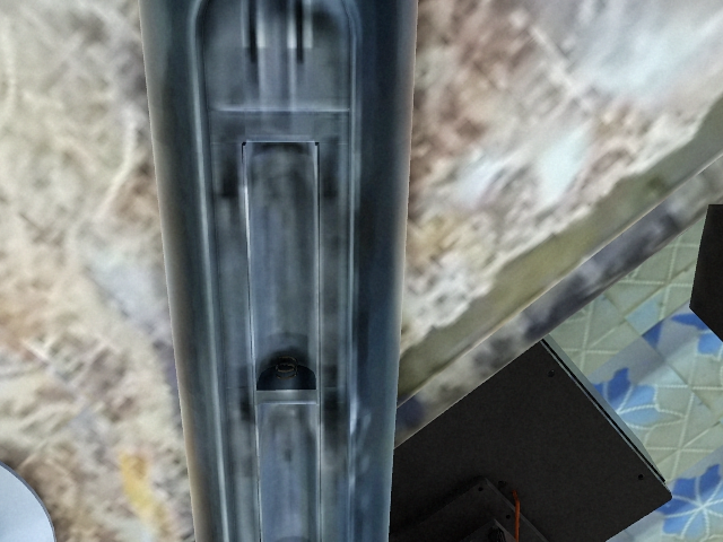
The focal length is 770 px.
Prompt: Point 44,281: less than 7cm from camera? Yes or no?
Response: No.

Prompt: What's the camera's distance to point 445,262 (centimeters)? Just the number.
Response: 15.0

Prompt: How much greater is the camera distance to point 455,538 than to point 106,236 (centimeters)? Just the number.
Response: 86.5

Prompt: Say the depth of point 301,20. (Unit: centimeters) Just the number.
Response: 11.9

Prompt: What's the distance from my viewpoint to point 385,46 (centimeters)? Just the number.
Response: 12.0

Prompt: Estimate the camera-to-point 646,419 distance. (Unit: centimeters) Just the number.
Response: 142.0

